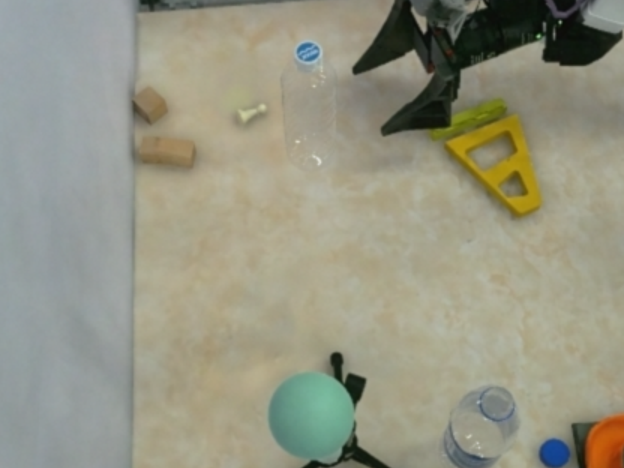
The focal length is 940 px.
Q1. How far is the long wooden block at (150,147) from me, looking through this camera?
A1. Roughly 116.1 cm.

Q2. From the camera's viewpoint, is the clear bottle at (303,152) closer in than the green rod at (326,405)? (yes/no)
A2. No.

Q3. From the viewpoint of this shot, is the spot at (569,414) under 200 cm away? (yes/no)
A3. Yes.

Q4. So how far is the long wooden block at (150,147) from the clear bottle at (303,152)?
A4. Roughly 19.5 cm.

